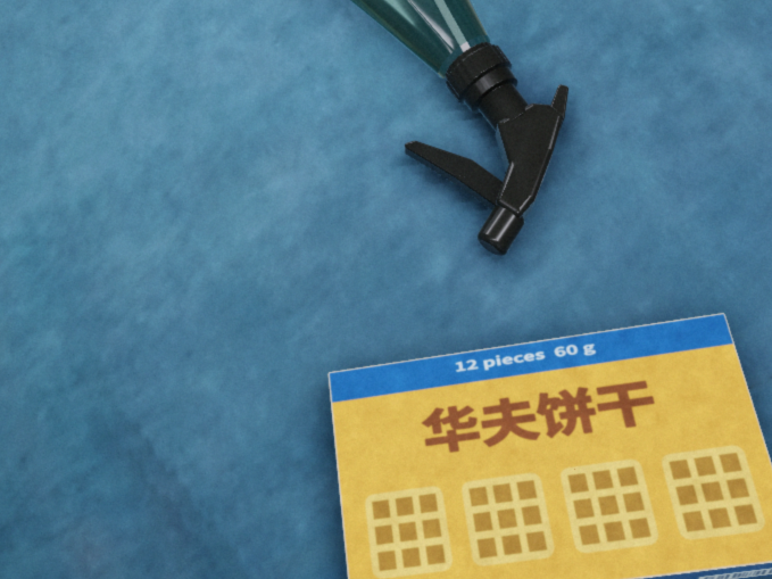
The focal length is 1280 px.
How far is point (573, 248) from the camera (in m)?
0.547
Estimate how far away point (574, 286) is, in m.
0.539
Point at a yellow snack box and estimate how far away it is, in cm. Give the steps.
Pixel: (459, 519)
Opposite edges: (339, 494), (765, 442)
Apparent size = √((765 − 339)² + (494 − 442)²) = 429 px
True size ≈ 15.9 cm
Distance from the camera = focal length × true size ÷ apparent size = 1280 × 15.9 ÷ 429 = 47.4 cm
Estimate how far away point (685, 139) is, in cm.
56.8
